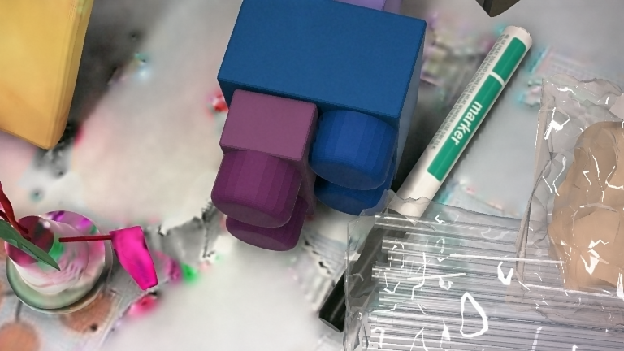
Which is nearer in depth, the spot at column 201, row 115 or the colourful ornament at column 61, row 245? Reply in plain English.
Closer: the colourful ornament at column 61, row 245

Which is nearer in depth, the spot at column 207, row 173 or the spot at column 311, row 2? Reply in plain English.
Closer: the spot at column 311, row 2

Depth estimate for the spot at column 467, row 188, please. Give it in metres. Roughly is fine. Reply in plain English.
That's 0.34 m.

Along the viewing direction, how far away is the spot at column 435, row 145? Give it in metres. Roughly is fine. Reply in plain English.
It's 0.34 m away.

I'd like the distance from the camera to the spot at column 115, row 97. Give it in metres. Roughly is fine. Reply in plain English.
0.36 m from the camera.

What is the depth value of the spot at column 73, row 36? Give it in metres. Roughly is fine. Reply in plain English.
Its depth is about 0.33 m.

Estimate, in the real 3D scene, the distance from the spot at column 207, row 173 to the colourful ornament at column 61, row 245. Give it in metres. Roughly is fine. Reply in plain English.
Straight line: 0.07 m.

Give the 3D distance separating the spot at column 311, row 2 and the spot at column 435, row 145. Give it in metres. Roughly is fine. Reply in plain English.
Estimated: 0.08 m.

